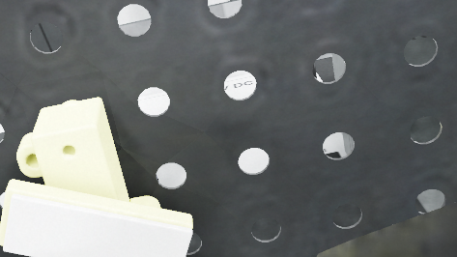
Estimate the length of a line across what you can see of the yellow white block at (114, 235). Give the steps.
Actual size ~ 3.2 cm
Endpoints: (2, 214), (187, 249)
Size in the image = sqrt((187 - 2)**2 + (249 - 214)**2) = 188 px
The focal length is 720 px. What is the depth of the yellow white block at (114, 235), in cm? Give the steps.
Distance = focal length * actual size / size in the image = 720 * 3.2 / 188 = 12.3 cm
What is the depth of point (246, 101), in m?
0.13
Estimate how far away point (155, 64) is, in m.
0.13
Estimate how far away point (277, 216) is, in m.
0.14
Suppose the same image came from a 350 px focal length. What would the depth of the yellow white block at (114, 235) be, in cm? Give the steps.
Distance = focal length * actual size / size in the image = 350 * 3.2 / 188 = 6.0 cm
